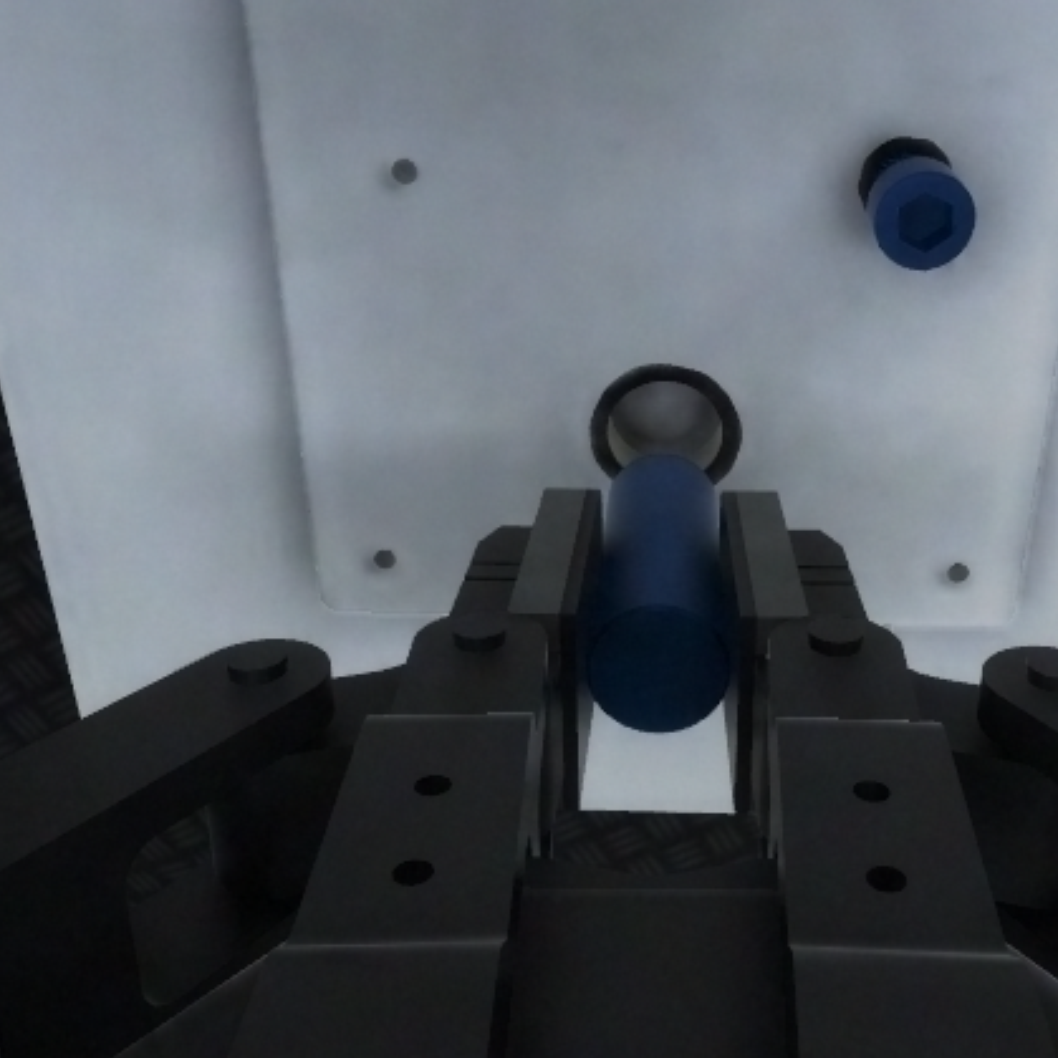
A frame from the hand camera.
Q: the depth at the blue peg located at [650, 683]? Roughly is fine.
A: 14 cm.
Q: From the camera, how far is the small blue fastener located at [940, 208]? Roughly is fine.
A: 16 cm.
